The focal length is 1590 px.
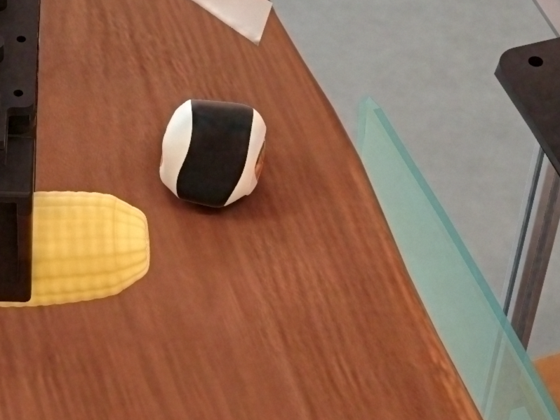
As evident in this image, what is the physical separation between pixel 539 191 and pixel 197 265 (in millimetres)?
498

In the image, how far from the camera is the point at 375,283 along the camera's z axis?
1.927 feet

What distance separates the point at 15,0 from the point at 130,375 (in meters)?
0.169

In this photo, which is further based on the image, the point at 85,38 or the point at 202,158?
the point at 85,38

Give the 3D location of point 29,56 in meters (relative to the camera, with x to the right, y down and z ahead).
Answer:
(-0.066, -0.041, 0.422)

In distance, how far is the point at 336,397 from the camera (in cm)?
55.4

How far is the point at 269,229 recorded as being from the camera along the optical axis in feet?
1.978

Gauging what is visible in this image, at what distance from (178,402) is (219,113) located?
0.111 m

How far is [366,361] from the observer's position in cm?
56.4

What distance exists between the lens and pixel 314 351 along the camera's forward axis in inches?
22.30

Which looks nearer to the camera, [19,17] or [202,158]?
[19,17]

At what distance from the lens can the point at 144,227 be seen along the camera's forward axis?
49.0cm

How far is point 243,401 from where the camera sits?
552 mm

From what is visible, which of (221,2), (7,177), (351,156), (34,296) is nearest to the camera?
(7,177)

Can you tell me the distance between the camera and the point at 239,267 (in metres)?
0.590

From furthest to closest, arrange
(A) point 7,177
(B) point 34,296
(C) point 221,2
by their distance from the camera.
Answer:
(C) point 221,2 → (B) point 34,296 → (A) point 7,177

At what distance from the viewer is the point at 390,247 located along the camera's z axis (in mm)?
599

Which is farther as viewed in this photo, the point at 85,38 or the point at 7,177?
the point at 85,38

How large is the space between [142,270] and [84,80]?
18.1cm

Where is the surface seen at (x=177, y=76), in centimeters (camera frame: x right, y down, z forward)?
(-4.2, -5.5, 65.5)

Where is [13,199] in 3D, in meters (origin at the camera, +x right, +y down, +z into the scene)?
(-0.070, -0.003, 0.416)

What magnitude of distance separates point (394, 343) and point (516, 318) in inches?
23.37
